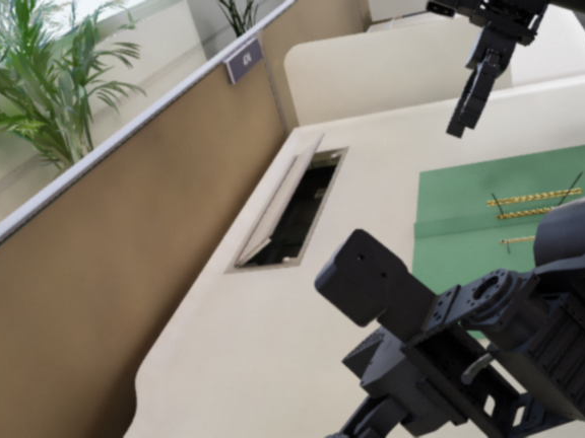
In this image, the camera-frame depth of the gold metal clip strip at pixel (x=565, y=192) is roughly 992mm.
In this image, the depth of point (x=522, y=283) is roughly 364mm.
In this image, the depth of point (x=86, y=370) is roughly 852mm.
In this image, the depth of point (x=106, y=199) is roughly 933mm.
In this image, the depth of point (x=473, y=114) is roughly 897mm.
